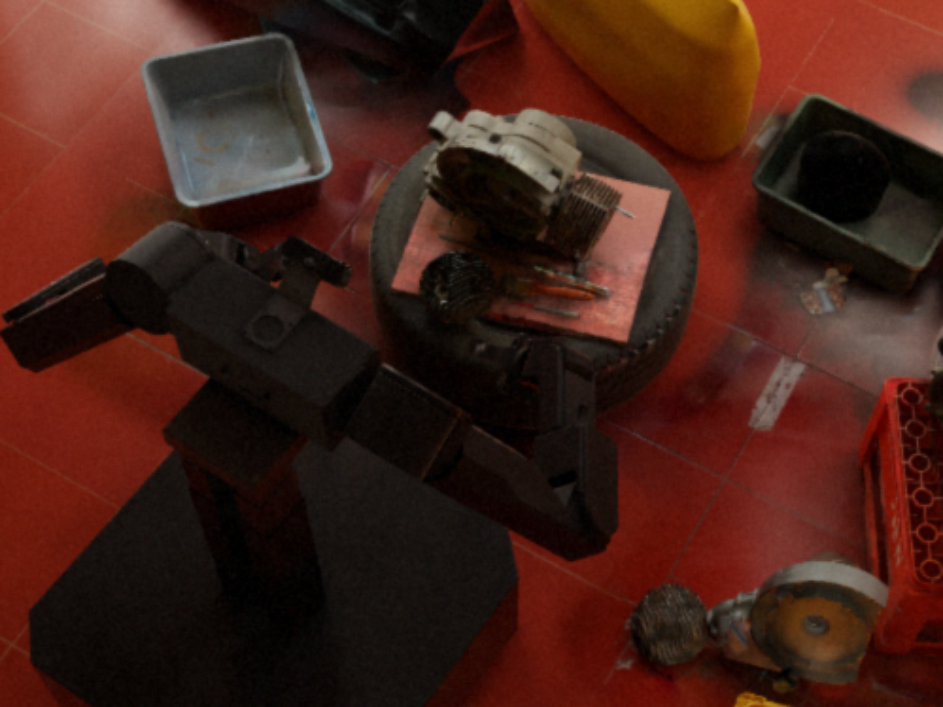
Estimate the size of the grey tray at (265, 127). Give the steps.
Real size ≈ 37.5 cm
Opposite edges: (215, 43), (264, 219)
Size in pixels = √((264 - 215)² + (219 - 43)²) = 183 px
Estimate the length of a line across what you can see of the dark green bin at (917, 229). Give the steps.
Real size ≈ 29.3 cm
Opposite edges: (822, 255), (889, 128)
Size in pixels = √((889 - 822)² + (255 - 128)²) = 144 px
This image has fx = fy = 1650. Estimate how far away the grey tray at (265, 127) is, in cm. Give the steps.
Distance = focal length × real size / size in pixels = 1650 × 37.5 / 183 = 338.1 cm
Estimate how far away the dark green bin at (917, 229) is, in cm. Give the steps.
Distance = focal length × real size / size in pixels = 1650 × 29.3 / 144 = 335.7 cm
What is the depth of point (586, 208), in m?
2.811
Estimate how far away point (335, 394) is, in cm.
206.2
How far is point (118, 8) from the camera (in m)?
3.595
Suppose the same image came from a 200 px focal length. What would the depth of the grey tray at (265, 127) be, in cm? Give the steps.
Distance = focal length × real size / size in pixels = 200 × 37.5 / 183 = 41.0 cm
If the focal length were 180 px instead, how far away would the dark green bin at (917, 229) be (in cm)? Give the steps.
Distance = focal length × real size / size in pixels = 180 × 29.3 / 144 = 36.6 cm
